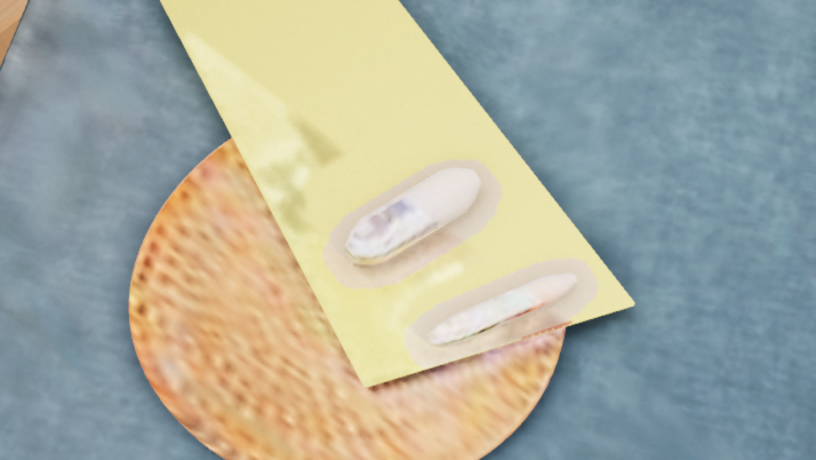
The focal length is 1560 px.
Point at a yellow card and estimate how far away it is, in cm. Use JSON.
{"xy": [424, 174], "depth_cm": 58.5}
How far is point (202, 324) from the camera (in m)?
0.560
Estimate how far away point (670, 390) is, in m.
0.570
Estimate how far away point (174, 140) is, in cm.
59.7
